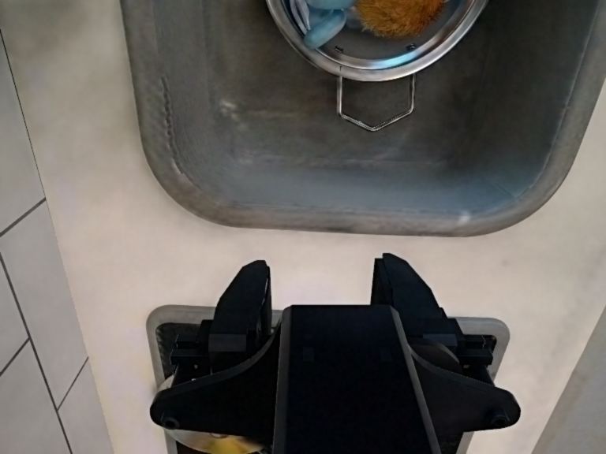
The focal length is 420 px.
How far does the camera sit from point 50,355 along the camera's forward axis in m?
0.200

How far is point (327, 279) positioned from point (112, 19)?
0.144 metres

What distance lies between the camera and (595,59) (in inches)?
6.18

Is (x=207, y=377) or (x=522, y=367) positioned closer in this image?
(x=207, y=377)

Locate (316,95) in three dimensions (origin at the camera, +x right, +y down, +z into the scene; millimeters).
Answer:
(8, -73, 233)

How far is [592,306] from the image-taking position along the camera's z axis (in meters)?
0.220

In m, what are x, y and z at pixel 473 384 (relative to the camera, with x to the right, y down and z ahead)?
(0.046, 0.042, 0.113)

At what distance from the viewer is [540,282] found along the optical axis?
8.37 inches

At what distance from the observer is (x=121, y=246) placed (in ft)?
0.665

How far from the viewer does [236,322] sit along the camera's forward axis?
5.10 inches

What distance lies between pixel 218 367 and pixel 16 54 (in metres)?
0.141

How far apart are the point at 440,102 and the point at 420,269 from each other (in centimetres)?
9.6

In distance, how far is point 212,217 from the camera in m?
0.189

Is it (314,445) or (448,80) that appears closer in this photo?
(314,445)

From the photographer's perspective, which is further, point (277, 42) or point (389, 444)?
point (277, 42)

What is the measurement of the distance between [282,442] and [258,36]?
0.659 feet

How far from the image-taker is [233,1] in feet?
0.691
